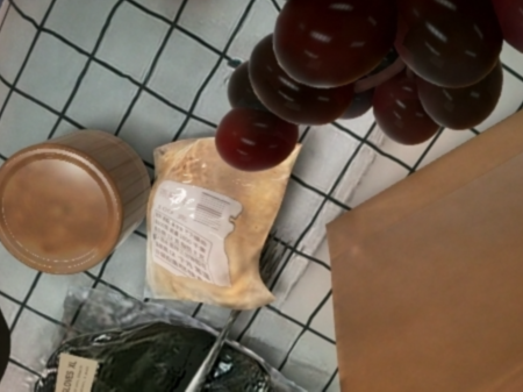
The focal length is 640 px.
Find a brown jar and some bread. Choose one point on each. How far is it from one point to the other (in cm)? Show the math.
Brown jar: at (77, 184), depth ≈ 39.6 cm
Bread: at (212, 234), depth ≈ 41.0 cm
Gap across the image ≈ 8.7 cm
Depth gap = 41.0 − 39.6 = 1.4 cm
Total distance = √(gap across the image² + depth gap²) = √(8.7² + 1.4²) = 8.8 cm
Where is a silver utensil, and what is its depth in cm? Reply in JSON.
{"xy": [199, 373], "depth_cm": 46.1}
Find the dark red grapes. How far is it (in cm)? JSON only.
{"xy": [393, 54], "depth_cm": 13.8}
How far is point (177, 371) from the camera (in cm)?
46.9
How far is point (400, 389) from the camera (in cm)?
24.7
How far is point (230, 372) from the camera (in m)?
0.47
